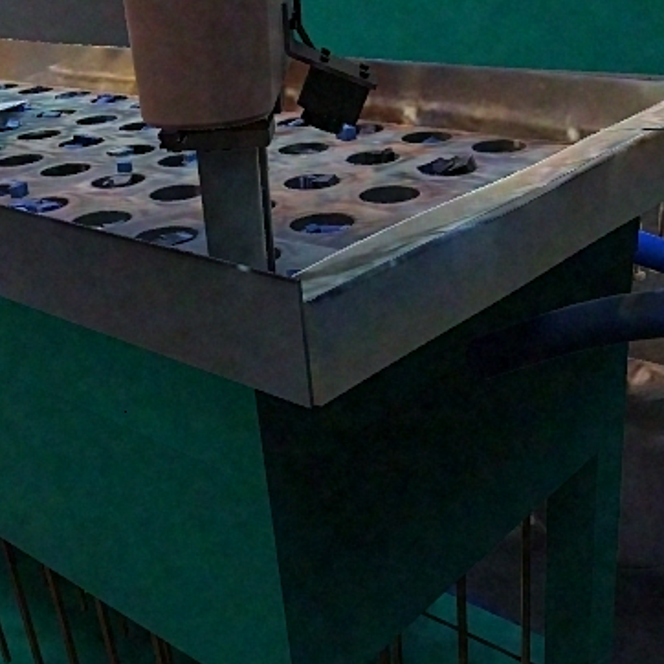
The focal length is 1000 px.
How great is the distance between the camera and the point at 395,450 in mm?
474

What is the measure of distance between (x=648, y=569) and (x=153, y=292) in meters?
1.321

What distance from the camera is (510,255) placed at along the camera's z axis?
41.5 centimetres

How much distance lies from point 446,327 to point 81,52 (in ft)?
2.216

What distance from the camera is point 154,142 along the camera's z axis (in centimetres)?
72.0

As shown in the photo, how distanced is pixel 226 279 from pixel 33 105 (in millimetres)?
622

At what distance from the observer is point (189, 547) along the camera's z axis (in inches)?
18.43

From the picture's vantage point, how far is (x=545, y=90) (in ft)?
2.123

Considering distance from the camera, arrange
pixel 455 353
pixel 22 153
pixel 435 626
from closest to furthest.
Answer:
pixel 455 353 < pixel 22 153 < pixel 435 626

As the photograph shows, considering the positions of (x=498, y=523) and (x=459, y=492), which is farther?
(x=498, y=523)

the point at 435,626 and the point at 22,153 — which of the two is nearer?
the point at 22,153

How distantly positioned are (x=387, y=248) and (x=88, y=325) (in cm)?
13.4

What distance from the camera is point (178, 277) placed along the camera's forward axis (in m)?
0.367

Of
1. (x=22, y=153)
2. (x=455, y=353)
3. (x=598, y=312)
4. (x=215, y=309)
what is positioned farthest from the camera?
(x=22, y=153)

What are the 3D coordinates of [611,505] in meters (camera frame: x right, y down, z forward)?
(0.192, 0.120, 0.697)

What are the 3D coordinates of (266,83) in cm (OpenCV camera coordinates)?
(-2.2, -8.1, 33.1)

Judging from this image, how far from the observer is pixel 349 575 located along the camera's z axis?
0.468 metres

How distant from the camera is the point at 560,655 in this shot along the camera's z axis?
75.0 cm

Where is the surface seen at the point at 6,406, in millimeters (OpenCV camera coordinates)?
(-180, 41, 542)

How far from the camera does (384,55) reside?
155.3 centimetres

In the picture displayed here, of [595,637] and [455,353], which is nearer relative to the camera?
[455,353]

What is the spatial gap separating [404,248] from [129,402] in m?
0.155

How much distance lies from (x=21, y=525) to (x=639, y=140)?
0.406 metres
